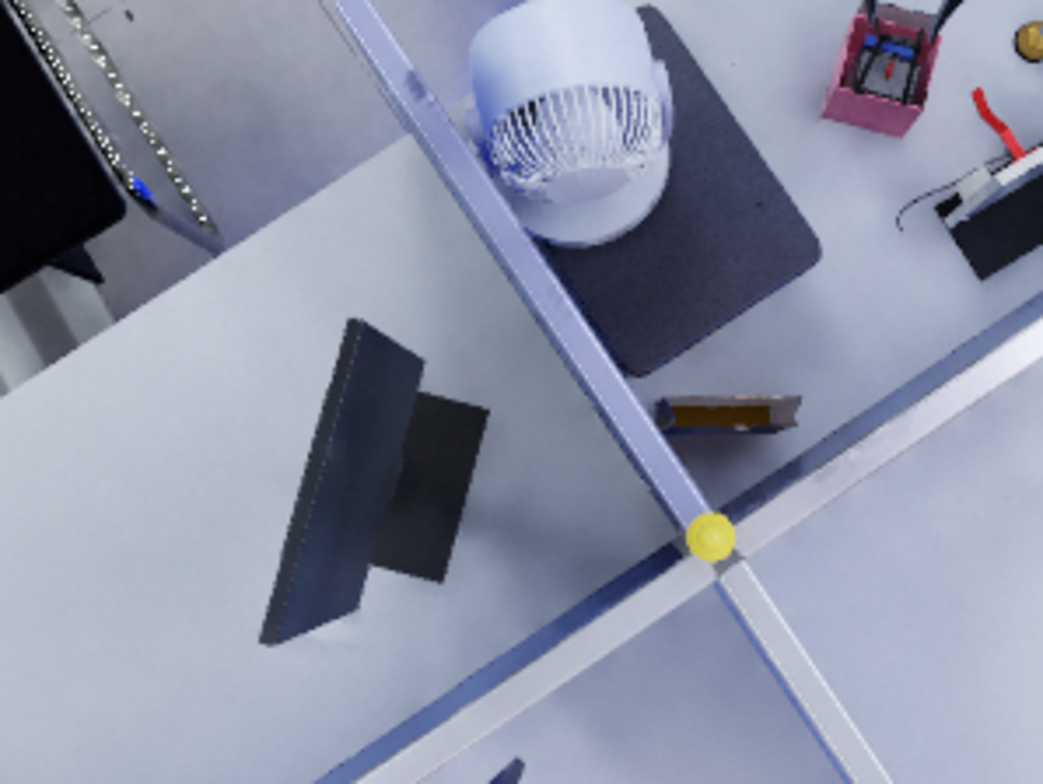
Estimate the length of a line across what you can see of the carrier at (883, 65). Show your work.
Actual size ≈ 13.3 cm
Edges: (868, 129), (894, 24)
Size in the image = sqrt((894 - 868)^2 + (129 - 24)^2) = 108 px
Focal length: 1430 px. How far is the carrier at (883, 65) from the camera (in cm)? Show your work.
Depth = focal length * actual size / size in the image = 1430 * 13.3 / 108 = 176.1 cm
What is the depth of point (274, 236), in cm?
177.6
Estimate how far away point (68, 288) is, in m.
2.504
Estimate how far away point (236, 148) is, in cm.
252.9
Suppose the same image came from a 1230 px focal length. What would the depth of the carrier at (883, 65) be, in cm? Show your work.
Depth = focal length * actual size / size in the image = 1230 * 13.3 / 108 = 151.5 cm
